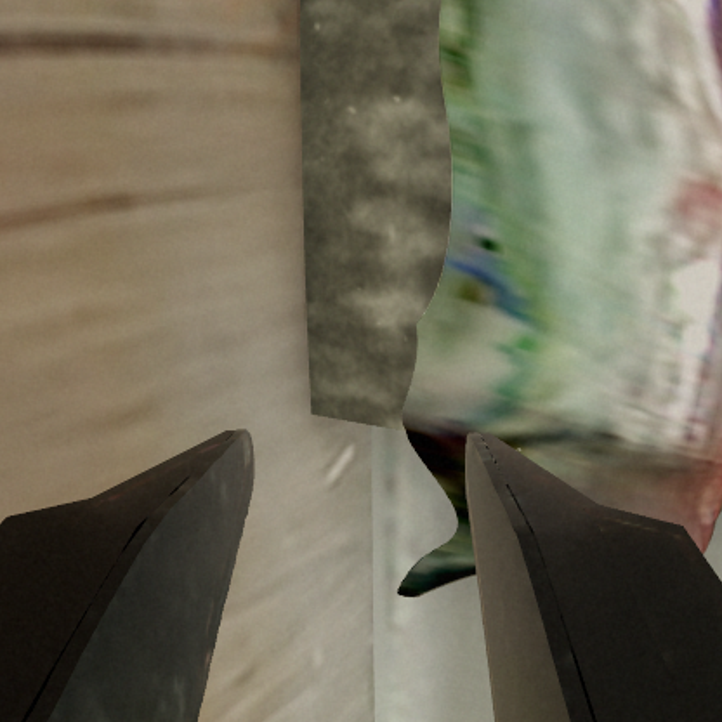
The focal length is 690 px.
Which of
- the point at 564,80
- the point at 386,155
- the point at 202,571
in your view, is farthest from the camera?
the point at 386,155

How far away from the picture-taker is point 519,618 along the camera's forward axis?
4.3 centimetres

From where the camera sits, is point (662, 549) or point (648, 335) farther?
point (648, 335)

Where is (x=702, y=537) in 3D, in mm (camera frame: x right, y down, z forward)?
(65, 34, 117)

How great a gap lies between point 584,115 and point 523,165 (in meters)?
0.013

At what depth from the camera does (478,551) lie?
0.221 ft

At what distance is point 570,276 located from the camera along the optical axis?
0.109 metres

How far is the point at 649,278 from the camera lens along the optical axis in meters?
0.105

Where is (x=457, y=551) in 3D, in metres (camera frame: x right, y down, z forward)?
(0.020, 0.040, 0.140)

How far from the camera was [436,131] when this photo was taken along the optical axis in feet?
0.379

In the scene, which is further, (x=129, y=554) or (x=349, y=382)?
(x=349, y=382)

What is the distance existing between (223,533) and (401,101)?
8.4 centimetres

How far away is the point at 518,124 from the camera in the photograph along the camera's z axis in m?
0.105

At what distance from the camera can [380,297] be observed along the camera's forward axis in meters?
0.132

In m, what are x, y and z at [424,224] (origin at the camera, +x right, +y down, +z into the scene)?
(0.011, -0.025, 0.122)

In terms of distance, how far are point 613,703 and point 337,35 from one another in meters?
0.120

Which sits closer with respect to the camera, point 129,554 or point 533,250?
point 129,554

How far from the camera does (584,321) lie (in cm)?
11.0

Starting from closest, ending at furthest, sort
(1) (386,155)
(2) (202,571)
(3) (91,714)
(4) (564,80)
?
1. (3) (91,714)
2. (2) (202,571)
3. (4) (564,80)
4. (1) (386,155)

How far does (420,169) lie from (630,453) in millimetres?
63

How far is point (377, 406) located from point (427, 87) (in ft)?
0.208

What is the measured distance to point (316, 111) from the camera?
126mm
